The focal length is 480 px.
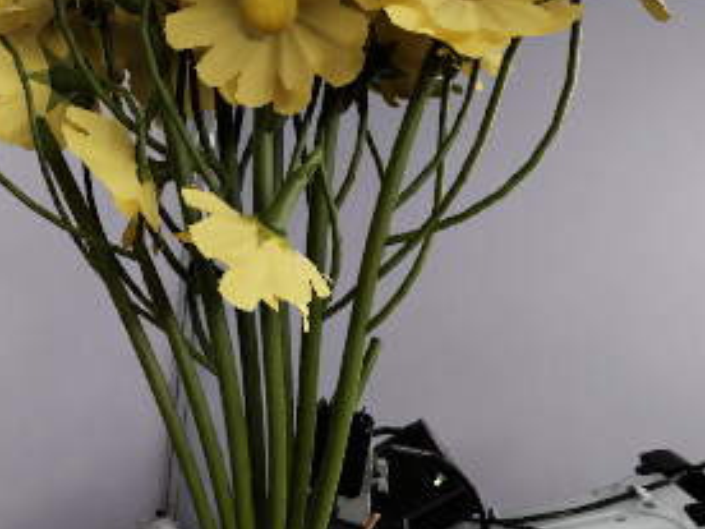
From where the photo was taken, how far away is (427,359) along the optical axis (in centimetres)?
69.8

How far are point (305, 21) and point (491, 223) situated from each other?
0.64m

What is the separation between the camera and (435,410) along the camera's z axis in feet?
2.27

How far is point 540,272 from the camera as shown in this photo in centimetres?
66.2

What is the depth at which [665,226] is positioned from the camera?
62.8 centimetres

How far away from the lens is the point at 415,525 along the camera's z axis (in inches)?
12.96

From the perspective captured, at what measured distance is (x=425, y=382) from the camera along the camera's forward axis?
69.8cm

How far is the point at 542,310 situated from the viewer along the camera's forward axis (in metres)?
0.66

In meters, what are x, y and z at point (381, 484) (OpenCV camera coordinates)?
(0.012, 0.130, 0.260)

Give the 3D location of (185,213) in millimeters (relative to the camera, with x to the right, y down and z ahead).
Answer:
(-25, -6, 67)

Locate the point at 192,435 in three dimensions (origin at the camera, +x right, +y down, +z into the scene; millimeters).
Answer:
(-316, 341, 822)

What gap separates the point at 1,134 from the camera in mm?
62

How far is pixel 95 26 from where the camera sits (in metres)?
0.08
